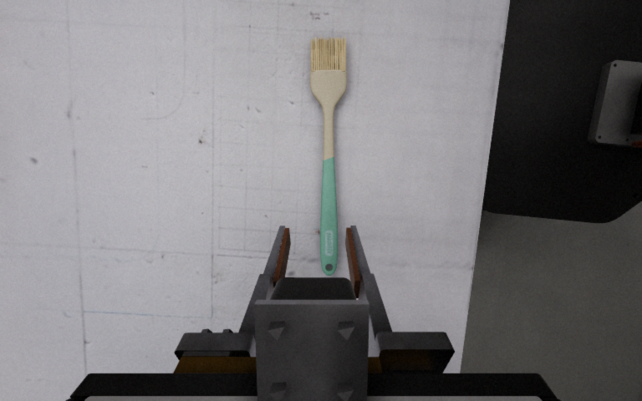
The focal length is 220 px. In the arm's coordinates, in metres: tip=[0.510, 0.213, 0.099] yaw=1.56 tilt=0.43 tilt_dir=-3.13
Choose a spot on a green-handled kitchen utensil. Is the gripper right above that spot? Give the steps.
Green-handled kitchen utensil: pixel (328, 73)
Where the gripper would land: (319, 223)
Gap right in the picture ≈ 0.007 m
Gap up in the picture ≈ 0.127 m
Picture right, in the arm's axes = (cos(yaw), sin(yaw)) = (cos(1.56), sin(1.56)) = (0.011, 1.000)
Picture up, in the arm's axes = (-sin(yaw), cos(yaw)) = (-1.000, 0.011)
Move = gap right × picture right + gap up × picture up = 0.007 × (0.011, 1.000) + 0.127 × (-1.000, 0.011) = (-0.127, 0.008) m
Target = tip + move = (0.510, 0.213) + (-0.127, 0.008) = (0.383, 0.221) m
Length of the move = √((-0.127)² + 0.008²) = 0.127 m
Lined up (within 0.02 m)? 0.127 ≥ 0.02, so no
